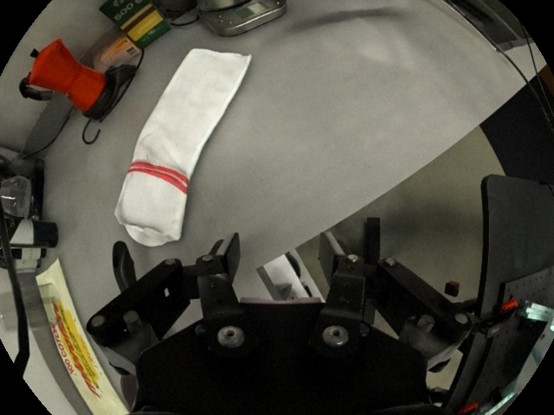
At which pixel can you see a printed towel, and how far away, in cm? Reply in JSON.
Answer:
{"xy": [69, 327], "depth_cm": 30.9}

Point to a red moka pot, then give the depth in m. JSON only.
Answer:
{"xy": [74, 86], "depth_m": 0.238}

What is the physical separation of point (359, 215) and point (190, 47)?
43.36 inches

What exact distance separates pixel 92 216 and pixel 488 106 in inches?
32.69

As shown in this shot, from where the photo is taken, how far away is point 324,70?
0.278 m

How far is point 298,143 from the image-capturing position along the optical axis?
0.271m

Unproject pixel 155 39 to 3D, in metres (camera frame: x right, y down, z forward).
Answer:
(-0.310, -0.430, 0.352)

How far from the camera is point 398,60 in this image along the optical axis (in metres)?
0.262

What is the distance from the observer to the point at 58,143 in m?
0.391

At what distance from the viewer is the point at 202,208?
281mm

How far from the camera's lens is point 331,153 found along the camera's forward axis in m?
0.263

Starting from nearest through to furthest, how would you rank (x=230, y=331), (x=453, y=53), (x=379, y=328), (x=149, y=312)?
1. (x=230, y=331)
2. (x=149, y=312)
3. (x=453, y=53)
4. (x=379, y=328)

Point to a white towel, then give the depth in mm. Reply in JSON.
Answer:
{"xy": [174, 118], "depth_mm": 293}

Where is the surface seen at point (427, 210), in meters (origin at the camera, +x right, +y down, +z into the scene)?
(0.921, 0.019, 1.068)

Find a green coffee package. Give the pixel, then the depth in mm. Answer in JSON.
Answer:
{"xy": [137, 25], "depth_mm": 285}

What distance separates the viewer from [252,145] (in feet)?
0.919

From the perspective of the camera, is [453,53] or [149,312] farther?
[453,53]

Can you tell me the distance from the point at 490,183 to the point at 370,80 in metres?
0.240

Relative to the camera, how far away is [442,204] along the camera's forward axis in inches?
41.45

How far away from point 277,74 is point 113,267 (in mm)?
357

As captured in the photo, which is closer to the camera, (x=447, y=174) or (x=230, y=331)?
(x=230, y=331)
